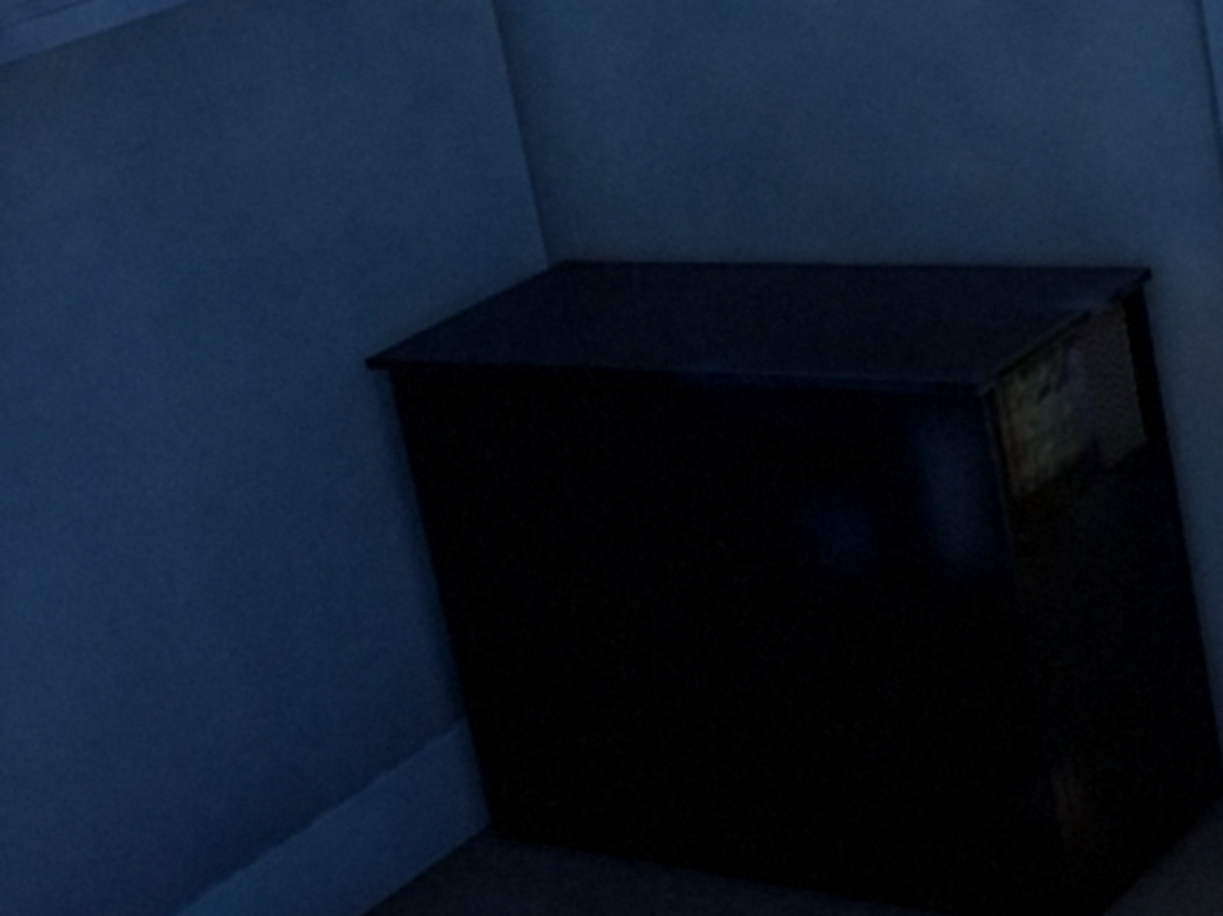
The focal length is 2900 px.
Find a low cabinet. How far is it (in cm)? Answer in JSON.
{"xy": [757, 476], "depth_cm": 327.1}
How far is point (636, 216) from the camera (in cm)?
375.8
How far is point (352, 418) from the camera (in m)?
3.576
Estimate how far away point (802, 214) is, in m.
3.601
